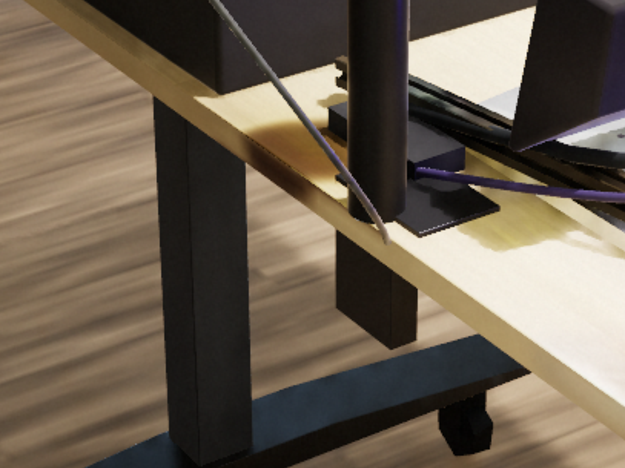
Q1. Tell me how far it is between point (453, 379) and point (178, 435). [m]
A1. approximately 0.3 metres

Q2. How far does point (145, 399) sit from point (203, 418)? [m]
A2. approximately 0.4 metres

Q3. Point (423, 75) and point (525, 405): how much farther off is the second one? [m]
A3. approximately 1.1 metres

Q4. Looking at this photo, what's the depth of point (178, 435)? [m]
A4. approximately 2.3 metres

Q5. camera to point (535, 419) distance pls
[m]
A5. approximately 2.6 metres

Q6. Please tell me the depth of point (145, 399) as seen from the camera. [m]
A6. approximately 2.6 metres

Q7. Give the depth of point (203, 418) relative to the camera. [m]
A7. approximately 2.3 metres

